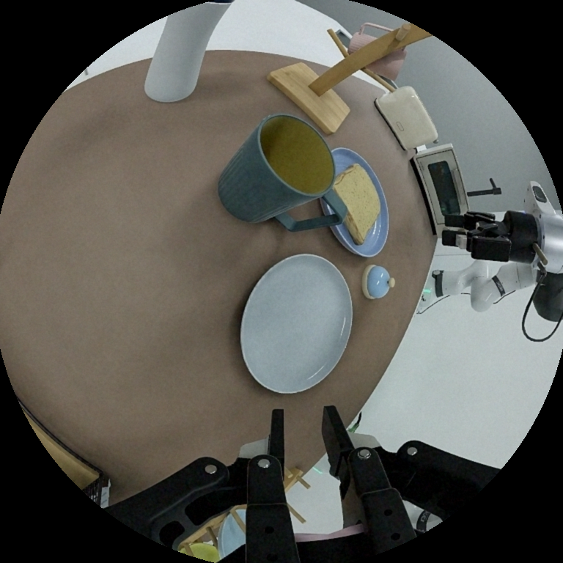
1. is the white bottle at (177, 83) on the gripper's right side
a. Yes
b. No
b. No
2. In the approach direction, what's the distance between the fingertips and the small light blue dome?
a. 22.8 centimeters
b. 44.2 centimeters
a. 22.8 centimeters
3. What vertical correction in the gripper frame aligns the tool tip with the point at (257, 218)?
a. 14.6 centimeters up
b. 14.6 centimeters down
a. 14.6 centimeters up
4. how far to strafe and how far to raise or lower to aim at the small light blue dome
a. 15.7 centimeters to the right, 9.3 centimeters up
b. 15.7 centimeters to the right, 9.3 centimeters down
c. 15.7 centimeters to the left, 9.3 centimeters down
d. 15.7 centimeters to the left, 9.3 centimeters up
a. 15.7 centimeters to the right, 9.3 centimeters up
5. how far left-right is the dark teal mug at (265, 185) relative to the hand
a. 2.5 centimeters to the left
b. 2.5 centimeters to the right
a. 2.5 centimeters to the left
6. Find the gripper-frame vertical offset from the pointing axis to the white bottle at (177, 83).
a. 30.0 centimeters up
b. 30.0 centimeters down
a. 30.0 centimeters up
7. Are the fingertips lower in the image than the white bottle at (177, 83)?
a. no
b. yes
b. yes
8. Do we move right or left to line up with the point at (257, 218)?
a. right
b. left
b. left
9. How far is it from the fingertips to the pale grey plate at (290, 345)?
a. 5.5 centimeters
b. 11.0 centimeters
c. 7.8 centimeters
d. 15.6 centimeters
d. 15.6 centimeters
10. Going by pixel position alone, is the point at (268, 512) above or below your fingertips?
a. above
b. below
b. below
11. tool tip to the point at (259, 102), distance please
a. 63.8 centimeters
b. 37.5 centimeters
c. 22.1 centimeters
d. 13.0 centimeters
b. 37.5 centimeters
